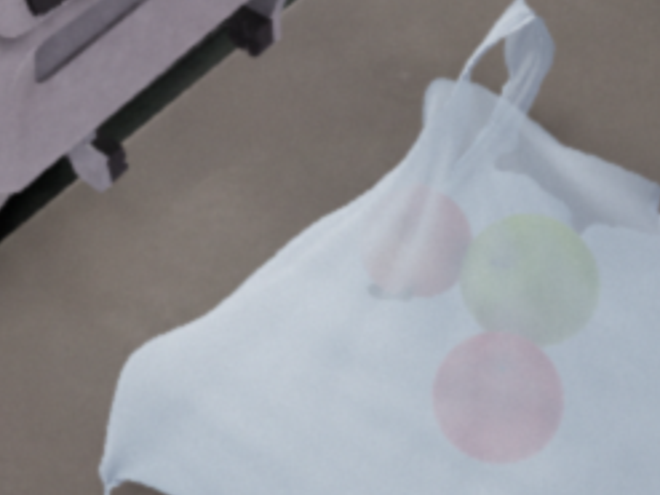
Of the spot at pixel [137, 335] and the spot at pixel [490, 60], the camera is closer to the spot at pixel [137, 335].
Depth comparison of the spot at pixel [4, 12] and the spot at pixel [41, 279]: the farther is the spot at pixel [41, 279].
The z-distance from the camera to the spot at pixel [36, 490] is 70cm.
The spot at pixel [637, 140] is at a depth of 84cm.
